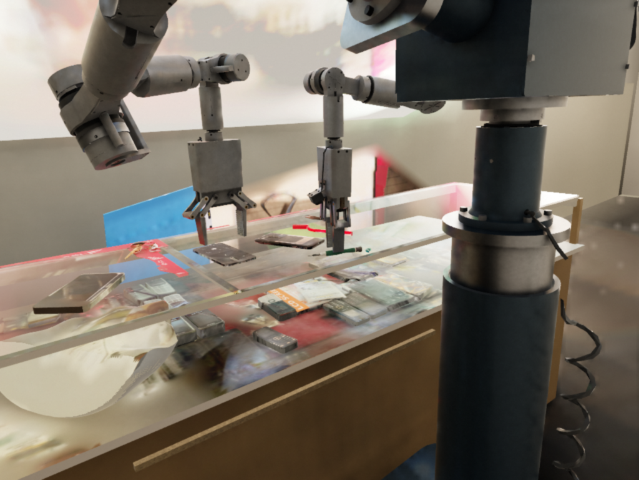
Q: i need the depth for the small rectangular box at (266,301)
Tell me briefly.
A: Roughly 1117 mm from the viewpoint.
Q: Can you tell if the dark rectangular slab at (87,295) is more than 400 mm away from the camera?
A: yes
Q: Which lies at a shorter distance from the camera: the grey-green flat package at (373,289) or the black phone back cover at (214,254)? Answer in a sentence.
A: The black phone back cover sits closer.
